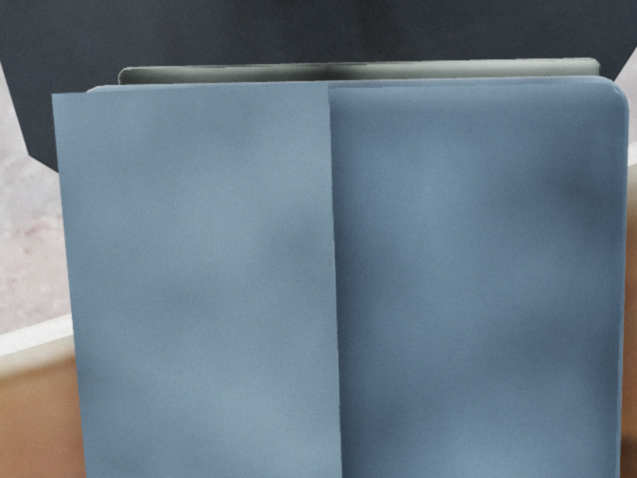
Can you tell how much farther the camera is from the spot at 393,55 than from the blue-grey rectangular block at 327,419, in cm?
That's about 53.2 centimeters.
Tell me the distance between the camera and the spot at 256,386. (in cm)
Close to 5.7 centimeters.
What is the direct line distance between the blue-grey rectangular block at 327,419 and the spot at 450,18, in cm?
Just about 57.7 centimeters.
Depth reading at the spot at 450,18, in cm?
The depth is 57.7 centimeters.
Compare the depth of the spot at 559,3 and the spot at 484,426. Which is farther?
The spot at 559,3, it's more distant.
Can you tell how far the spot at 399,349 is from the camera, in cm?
5.8 centimeters from the camera.
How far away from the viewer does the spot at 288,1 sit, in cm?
Approximately 59.5 centimeters.
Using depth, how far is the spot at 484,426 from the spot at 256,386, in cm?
I get 2.1 centimeters.
